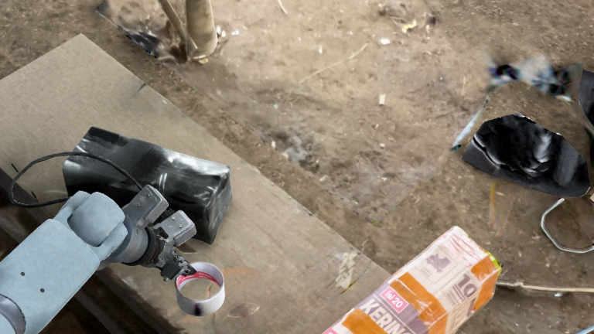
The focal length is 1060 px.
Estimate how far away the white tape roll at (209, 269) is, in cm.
175.4
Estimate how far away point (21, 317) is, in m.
1.293
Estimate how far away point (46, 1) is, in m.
2.837
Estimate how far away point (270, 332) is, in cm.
186.1
